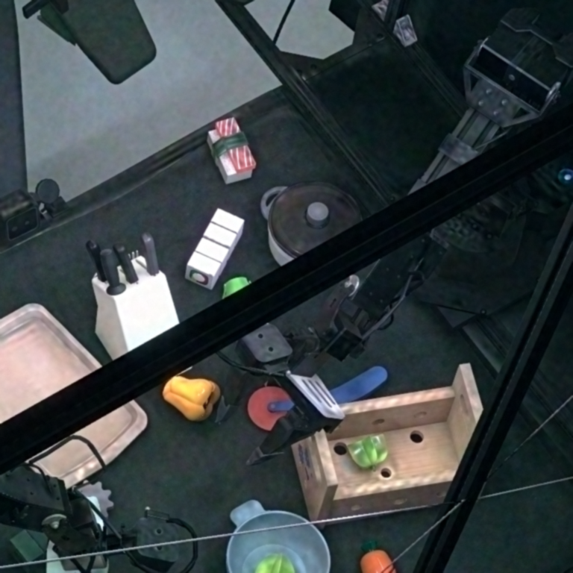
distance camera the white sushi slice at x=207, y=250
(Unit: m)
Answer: Looks like 2.78 meters.
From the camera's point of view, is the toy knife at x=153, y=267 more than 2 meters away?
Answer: yes
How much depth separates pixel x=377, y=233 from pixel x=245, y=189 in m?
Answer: I'd say 1.52 meters.
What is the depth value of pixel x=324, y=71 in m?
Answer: Maybe 2.98 meters.
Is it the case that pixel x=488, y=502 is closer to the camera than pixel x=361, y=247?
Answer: no
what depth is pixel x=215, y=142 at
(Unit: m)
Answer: Depth: 2.87 meters.
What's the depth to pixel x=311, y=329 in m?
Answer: The depth is 2.48 meters.
